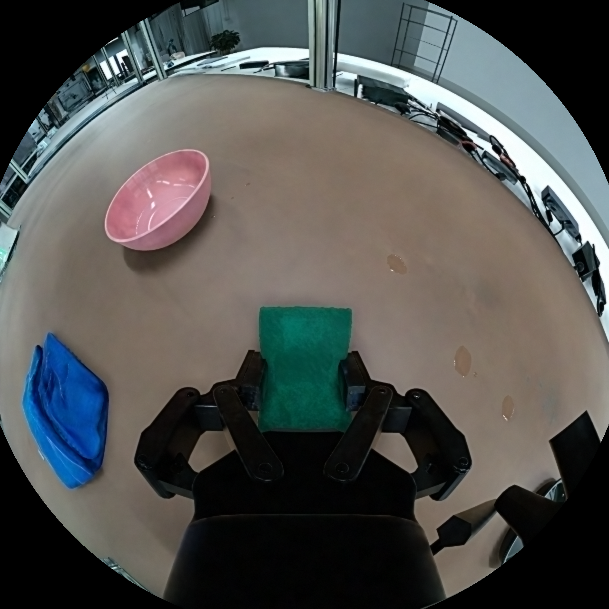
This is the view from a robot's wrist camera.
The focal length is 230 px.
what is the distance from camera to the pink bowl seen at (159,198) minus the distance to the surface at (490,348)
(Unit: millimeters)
approximately 47 mm
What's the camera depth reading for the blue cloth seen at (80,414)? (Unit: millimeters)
approximately 132 mm
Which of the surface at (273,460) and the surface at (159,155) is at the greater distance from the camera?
the surface at (159,155)
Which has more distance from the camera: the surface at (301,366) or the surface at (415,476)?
the surface at (301,366)
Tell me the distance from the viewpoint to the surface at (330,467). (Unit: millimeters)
approximately 62 mm
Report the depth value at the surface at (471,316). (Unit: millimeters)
approximately 191 mm
